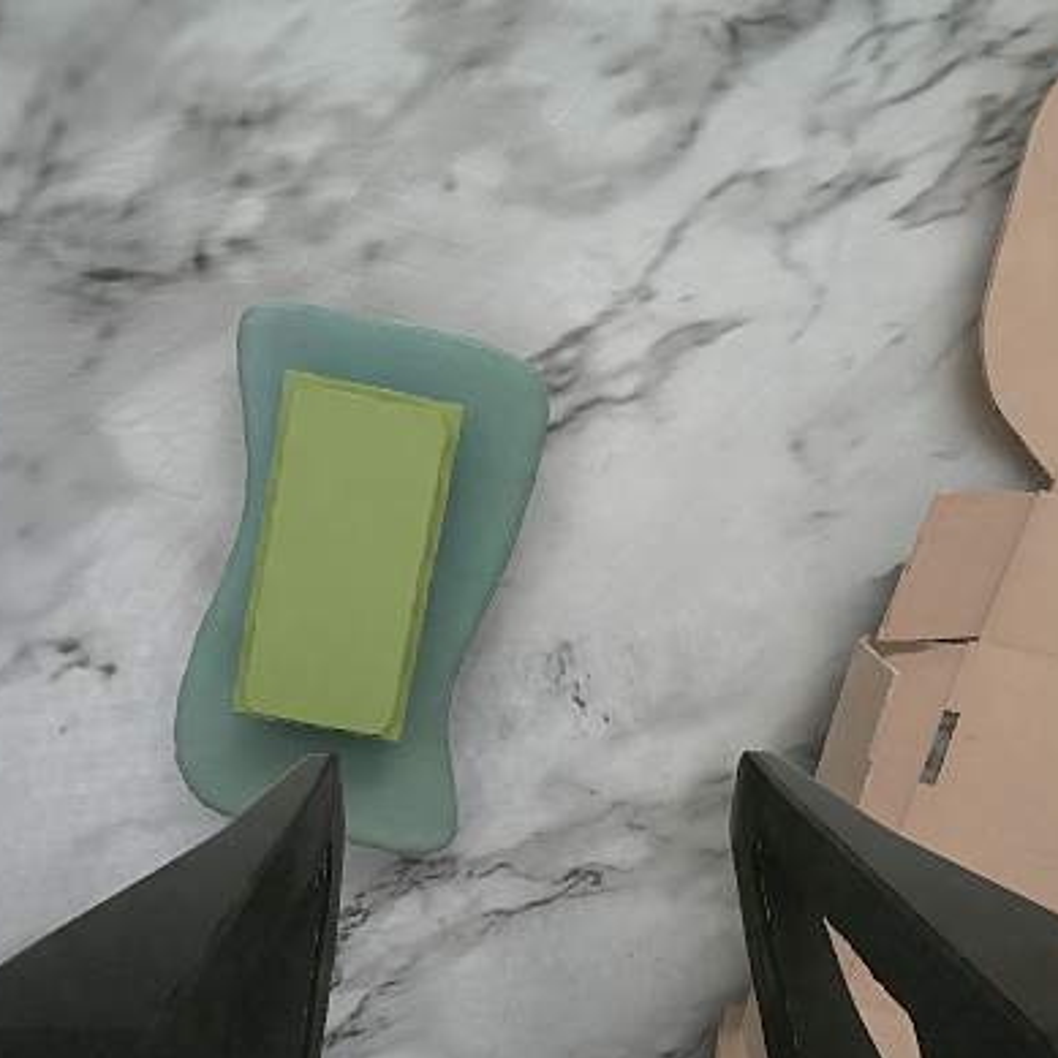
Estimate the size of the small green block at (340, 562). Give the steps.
True span: about 6.2 cm
Opposite edges: (309, 725), (375, 386)
Span in the image = sqrt((375 - 309)^2 + (725 - 386)^2) = 345 px
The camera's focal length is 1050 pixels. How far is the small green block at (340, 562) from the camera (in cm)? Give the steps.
Distance from the camera = focal length * true span / span in the image = 1050 * 6.2 / 345 = 18.9 cm
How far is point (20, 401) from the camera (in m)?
0.227
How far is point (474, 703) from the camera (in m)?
0.251
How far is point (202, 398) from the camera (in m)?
0.229
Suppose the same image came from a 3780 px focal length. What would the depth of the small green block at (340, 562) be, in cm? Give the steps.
Distance from the camera = focal length * true span / span in the image = 3780 * 6.2 / 345 = 67.9 cm
